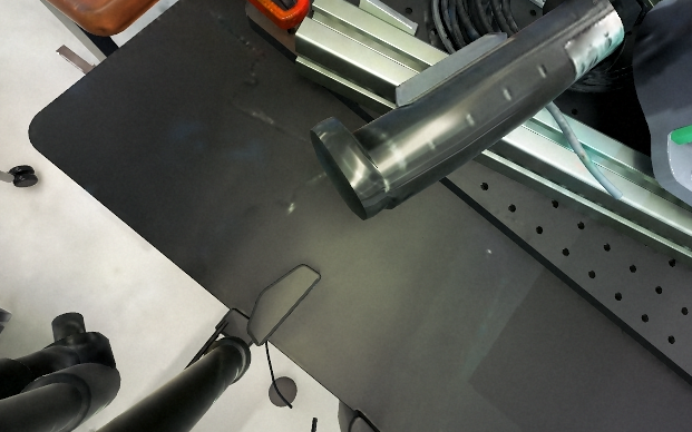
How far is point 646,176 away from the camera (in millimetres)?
212

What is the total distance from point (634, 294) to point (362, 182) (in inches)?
9.19

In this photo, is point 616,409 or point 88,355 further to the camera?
point 616,409

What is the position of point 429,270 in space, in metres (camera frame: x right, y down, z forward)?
(0.061, 0.039, 0.242)

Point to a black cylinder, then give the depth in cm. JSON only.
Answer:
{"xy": [367, 178], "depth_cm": 15.6}

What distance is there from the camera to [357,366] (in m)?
0.227

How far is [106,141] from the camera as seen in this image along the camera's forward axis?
0.234 meters

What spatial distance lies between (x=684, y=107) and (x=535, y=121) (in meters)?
0.077

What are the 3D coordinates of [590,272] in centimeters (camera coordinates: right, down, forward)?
(18.1, 4.2, 24.3)

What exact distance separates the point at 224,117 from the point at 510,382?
273mm

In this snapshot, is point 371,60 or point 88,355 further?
point 371,60

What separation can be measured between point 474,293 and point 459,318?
21 millimetres

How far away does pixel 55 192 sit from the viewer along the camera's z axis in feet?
3.256

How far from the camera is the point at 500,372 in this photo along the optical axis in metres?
0.236

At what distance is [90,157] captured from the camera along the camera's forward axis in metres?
0.232

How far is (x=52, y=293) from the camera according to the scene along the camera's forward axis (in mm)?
950

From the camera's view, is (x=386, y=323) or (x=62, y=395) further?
(x=386, y=323)

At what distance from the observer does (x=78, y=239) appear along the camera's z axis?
3.206ft
